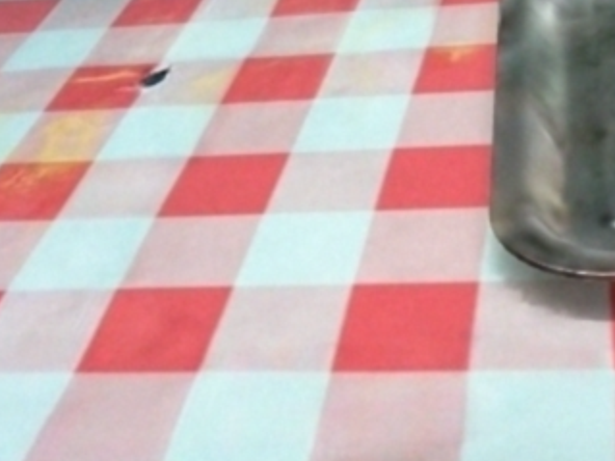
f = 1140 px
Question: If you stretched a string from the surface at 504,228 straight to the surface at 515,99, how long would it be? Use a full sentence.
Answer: Measured point to point, the surface at 504,228 and the surface at 515,99 are 0.077 meters apart.

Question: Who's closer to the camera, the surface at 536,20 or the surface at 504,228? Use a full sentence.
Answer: For the surface at 536,20 versus the surface at 504,228, closer to the camera is the surface at 504,228.

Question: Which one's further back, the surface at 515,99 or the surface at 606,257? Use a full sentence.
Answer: Depth comparison of the surface at 515,99 and the surface at 606,257: the farther is the surface at 515,99.

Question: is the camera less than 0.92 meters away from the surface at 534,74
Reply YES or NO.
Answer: YES

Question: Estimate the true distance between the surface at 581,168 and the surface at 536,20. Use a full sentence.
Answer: The 3D distance between the surface at 581,168 and the surface at 536,20 comes to 0.097 meters.

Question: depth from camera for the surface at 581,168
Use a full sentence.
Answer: The surface at 581,168 is at a depth of 0.382 meters.

